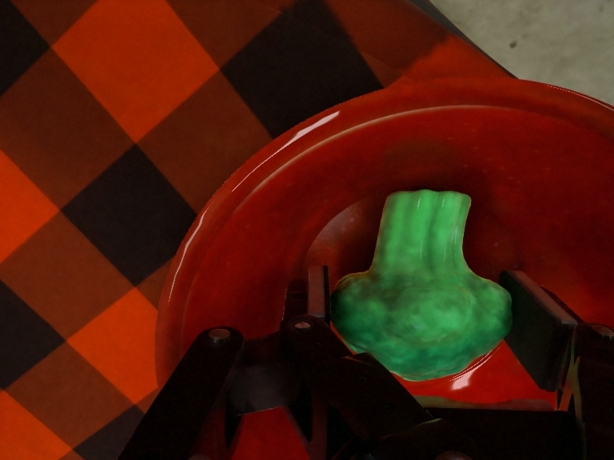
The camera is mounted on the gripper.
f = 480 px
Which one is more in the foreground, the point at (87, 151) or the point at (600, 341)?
The point at (600, 341).
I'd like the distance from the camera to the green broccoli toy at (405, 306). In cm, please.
13 cm.
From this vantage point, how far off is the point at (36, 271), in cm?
19 cm.
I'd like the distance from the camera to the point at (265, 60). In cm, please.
16 cm.
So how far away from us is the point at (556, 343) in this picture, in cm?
13 cm.
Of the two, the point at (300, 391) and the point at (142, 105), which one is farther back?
The point at (142, 105).
